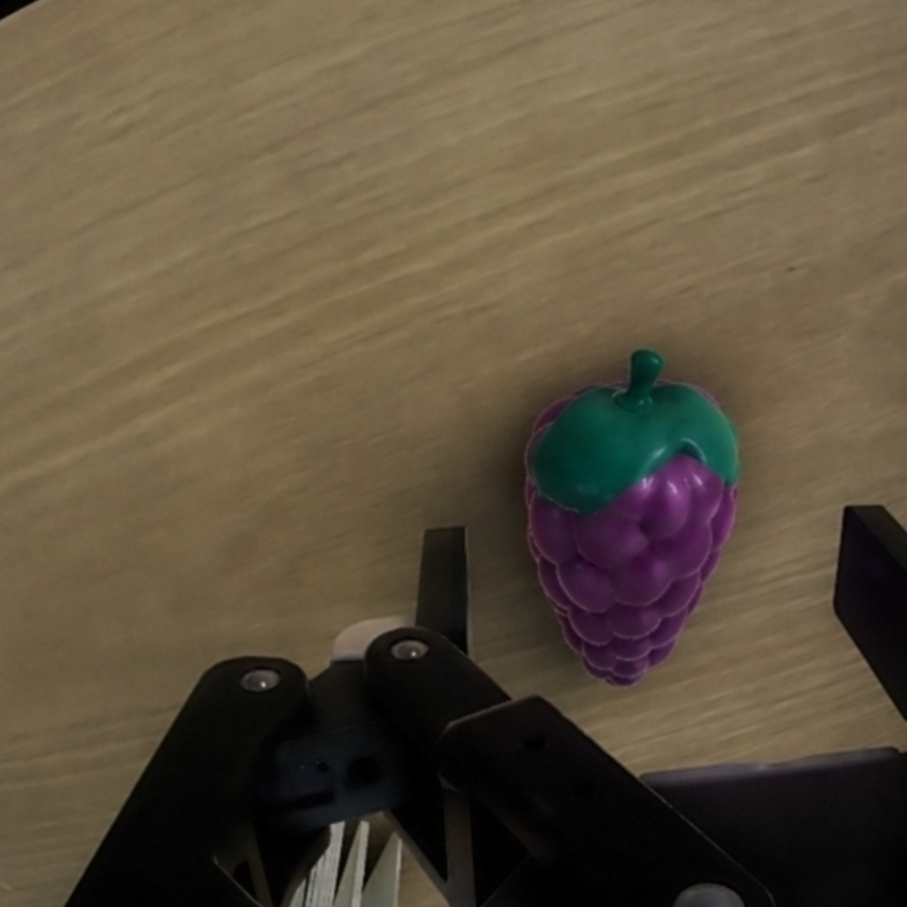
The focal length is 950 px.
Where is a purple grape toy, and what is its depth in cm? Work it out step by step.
Position in the image: (629, 594)
Edge pixels: (526, 467), (719, 560)
Size in pixels = √((719 - 526)² + (560 - 467)²) = 214 px
Real size ≈ 4.4 cm
Distance = focal length · real size / size in pixels = 950 · 4.4 / 214 = 19.5 cm
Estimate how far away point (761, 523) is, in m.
0.219
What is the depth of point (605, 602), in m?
0.185
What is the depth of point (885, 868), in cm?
7.6
